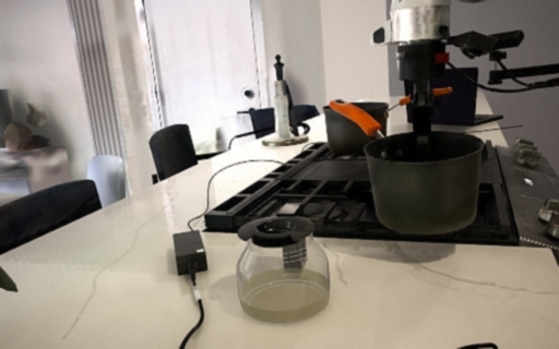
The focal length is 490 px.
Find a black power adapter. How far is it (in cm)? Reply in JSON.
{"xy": [190, 244], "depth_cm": 78.0}
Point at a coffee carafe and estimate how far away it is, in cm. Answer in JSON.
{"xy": [299, 280], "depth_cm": 56.8}
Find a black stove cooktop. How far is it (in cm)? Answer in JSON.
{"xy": [323, 187], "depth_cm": 107.9}
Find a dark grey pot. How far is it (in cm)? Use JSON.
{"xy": [439, 199], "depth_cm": 65.4}
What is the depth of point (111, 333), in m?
0.60
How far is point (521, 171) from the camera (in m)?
1.16
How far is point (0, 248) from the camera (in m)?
1.07
